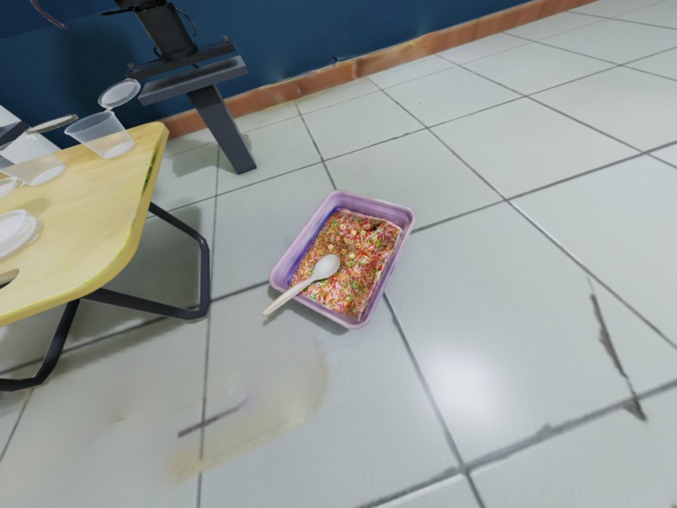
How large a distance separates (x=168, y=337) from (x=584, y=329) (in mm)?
628

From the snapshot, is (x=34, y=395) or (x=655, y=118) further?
(x=655, y=118)

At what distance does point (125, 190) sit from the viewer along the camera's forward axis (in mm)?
199

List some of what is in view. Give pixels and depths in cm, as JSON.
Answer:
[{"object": "white plastic spoon", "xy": [323, 271], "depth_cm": 31.9}, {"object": "empty cup", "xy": [118, 139], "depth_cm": 23.6}, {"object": "purple plastic container", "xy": [344, 295], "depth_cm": 29.9}]

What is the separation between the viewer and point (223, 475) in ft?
0.795

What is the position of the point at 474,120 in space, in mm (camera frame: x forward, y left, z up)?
(540, -367, 360)

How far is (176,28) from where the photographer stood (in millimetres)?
340

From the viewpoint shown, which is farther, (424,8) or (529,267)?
(424,8)

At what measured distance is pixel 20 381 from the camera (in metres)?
0.299

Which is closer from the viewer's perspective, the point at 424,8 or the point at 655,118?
the point at 655,118

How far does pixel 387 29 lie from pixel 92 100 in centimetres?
99.9

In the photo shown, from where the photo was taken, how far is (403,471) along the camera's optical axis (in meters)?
0.222

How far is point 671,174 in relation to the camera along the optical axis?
36.7 cm

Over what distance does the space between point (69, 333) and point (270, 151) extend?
597 millimetres

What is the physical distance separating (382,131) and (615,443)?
68.2cm

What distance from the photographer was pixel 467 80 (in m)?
0.661

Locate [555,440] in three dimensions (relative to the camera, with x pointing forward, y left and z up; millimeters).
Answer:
(218, -236, -203)

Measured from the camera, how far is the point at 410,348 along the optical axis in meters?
0.283
